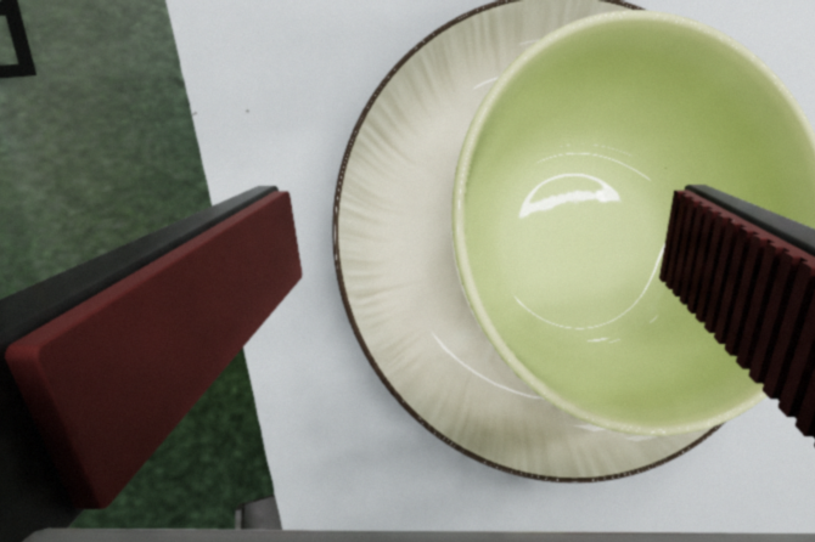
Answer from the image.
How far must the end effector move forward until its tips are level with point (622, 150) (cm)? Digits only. 7.7
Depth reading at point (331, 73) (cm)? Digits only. 19.2
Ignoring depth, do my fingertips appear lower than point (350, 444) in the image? no
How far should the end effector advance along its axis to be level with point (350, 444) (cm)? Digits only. 2.6
